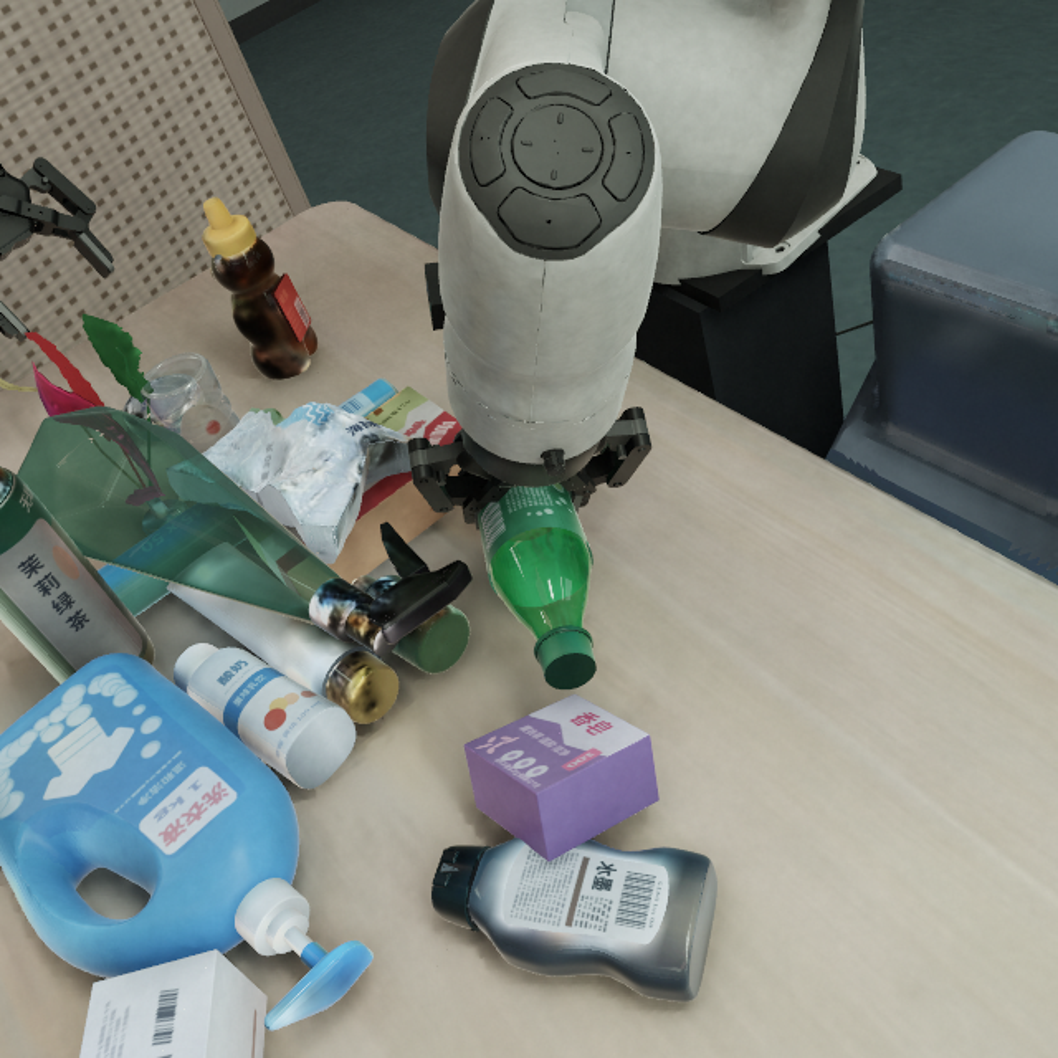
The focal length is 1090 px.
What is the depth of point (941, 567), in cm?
62.5
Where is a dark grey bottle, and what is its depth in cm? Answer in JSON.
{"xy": [548, 911], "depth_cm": 50.2}
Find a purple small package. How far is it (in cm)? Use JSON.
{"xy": [600, 782], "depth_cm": 52.3}
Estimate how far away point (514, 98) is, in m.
0.380
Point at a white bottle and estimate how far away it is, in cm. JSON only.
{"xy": [255, 696], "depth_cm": 63.3}
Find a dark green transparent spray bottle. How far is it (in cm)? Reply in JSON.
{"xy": [138, 503], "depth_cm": 65.8}
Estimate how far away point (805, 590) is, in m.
0.639
